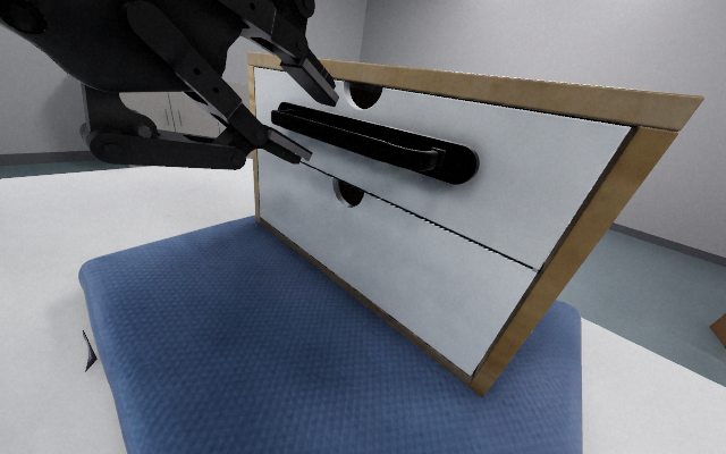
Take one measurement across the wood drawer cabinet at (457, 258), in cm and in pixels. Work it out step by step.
True size ≈ 21.8 cm
Edges: (447, 371), (476, 73)
Size in pixels = √((476 - 447)² + (371 - 73)²) = 299 px
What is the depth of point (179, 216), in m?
0.413
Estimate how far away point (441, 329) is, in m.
0.198
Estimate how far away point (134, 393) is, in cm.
15.8
